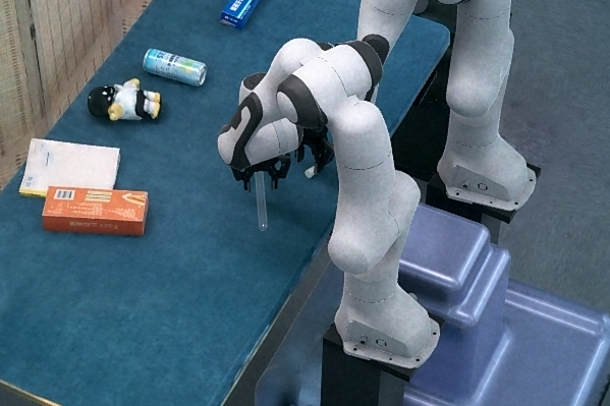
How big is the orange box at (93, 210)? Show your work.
True span ≈ 22.9 cm
Edges: (43, 207), (146, 214)
Apparent span = √((146 - 43)² + (214 - 207)²) = 103 px
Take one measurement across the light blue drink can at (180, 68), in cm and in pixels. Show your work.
True span ≈ 15.1 cm
Edges: (144, 58), (205, 76)
Apparent span = √((205 - 144)² + (76 - 58)²) = 64 px
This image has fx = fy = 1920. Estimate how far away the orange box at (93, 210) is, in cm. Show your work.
Distance from the camera = focal length · true span / apparent span = 1920 · 22.9 / 103 = 426.9 cm
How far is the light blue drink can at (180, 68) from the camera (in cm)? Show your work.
Distance from the camera = focal length · true span / apparent span = 1920 · 15.1 / 64 = 453.0 cm
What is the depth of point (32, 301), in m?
4.14
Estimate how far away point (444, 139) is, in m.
5.15
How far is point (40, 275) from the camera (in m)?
4.19
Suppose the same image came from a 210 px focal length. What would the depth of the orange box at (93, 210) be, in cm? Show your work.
Distance from the camera = focal length · true span / apparent span = 210 · 22.9 / 103 = 46.7 cm
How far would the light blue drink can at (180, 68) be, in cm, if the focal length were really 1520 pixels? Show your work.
Distance from the camera = focal length · true span / apparent span = 1520 · 15.1 / 64 = 358.6 cm
